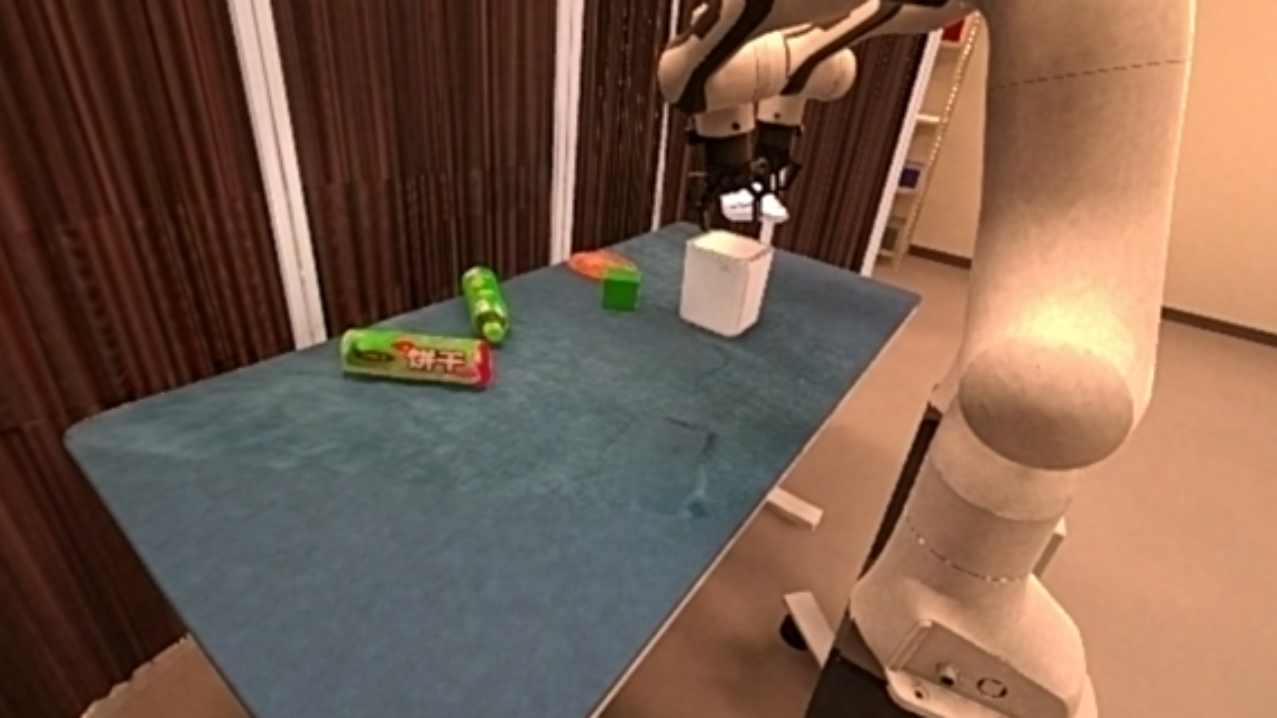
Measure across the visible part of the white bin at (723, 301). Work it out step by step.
Real span ~ 15.5 cm
Opposite edges: (682, 289), (760, 296)
Span in pixels = sqrt((760 - 682)**2 + (296 - 289)**2) = 78 px
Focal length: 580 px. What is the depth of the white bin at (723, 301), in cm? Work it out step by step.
Depth = focal length * real span / span in pixels = 580 * 15.5 / 78 = 115.3 cm
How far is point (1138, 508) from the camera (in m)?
1.943
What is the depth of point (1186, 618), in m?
1.555
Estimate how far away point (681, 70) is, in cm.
72.9
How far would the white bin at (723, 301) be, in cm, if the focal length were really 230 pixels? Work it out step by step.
Depth = focal length * real span / span in pixels = 230 * 15.5 / 78 = 45.7 cm
